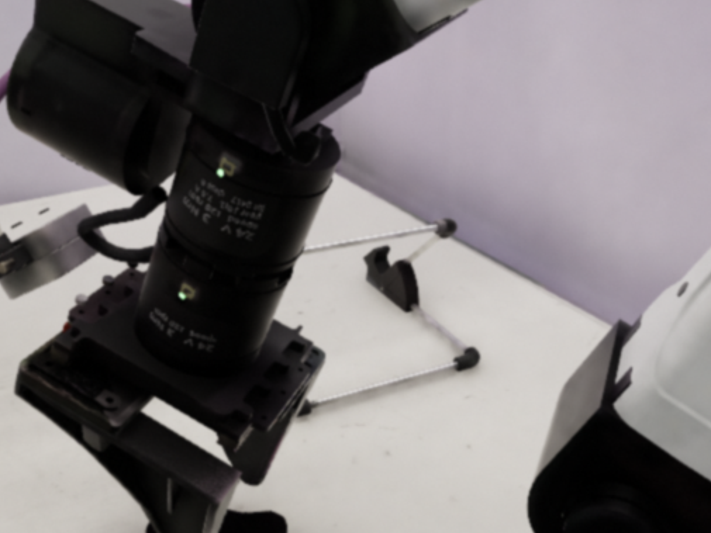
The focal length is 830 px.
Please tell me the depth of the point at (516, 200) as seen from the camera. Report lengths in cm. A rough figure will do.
Estimated at 85 cm.
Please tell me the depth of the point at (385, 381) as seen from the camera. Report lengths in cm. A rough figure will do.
Estimated at 57 cm.
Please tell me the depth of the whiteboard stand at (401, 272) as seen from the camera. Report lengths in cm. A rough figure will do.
Estimated at 67 cm.
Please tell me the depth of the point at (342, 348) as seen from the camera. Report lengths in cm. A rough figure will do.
Estimated at 63 cm.
